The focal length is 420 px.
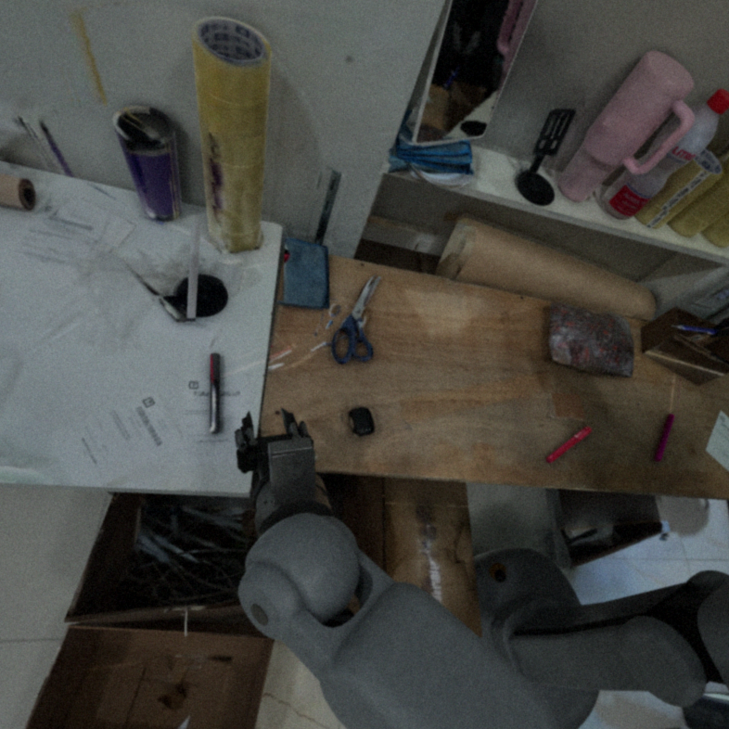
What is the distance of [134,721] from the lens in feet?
3.85

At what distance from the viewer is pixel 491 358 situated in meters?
0.88

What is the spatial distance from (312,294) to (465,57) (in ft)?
1.47

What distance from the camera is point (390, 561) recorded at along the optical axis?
0.98m

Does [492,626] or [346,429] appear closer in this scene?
[346,429]

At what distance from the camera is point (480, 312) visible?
0.93m

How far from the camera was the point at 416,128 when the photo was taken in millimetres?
696

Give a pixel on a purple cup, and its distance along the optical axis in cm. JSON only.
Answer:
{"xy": [156, 190], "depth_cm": 75.2}

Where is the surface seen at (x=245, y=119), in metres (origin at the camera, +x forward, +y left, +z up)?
(0.601, 0.159, 0.331)

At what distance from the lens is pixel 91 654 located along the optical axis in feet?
3.99

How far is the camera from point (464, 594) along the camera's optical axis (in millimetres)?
983

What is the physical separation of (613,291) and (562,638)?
87.1 centimetres

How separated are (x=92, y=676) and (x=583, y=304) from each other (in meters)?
1.69

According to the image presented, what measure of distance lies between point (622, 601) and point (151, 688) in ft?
4.31

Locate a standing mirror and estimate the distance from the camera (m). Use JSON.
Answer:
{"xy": [476, 69], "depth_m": 0.658}

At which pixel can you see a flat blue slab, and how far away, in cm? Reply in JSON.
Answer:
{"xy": [304, 262], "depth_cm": 84.7}

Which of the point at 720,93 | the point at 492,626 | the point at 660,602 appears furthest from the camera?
the point at 492,626

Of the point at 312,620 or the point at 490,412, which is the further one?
the point at 490,412

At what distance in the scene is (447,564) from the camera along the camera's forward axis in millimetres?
1006

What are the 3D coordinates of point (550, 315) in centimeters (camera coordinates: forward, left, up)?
(93.9, -43.0, 10.9)
